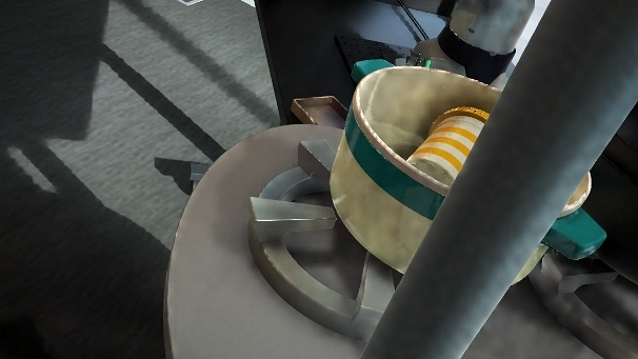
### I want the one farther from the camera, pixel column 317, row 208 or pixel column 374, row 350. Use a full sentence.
Comparing how far pixel column 317, row 208 and pixel column 374, row 350 are from the camera, the farther is pixel column 317, row 208.

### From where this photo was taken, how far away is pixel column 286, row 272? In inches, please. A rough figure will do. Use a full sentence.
The camera is separated from pixel column 286, row 272 by 13 inches.

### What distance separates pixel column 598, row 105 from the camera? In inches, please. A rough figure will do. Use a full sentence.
From the lens, pixel column 598, row 105 is about 5 inches away.

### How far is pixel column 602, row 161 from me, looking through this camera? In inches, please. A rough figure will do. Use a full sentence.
Relative to the camera, pixel column 602, row 161 sits at a depth of 13 inches.

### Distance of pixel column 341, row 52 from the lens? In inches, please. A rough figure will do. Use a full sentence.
From the look of it, pixel column 341, row 52 is 51 inches from the camera.

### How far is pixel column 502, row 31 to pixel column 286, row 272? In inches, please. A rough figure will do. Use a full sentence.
As the crow flies, pixel column 502, row 31 to pixel column 286, row 272 is 31 inches.

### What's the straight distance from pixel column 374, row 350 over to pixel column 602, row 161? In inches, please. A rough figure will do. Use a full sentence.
In the real scene, pixel column 374, row 350 and pixel column 602, row 161 are separated by 8 inches, point to point.

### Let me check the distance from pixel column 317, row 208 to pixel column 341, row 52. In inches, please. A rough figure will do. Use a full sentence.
The distance of pixel column 317, row 208 from pixel column 341, row 52 is about 39 inches.

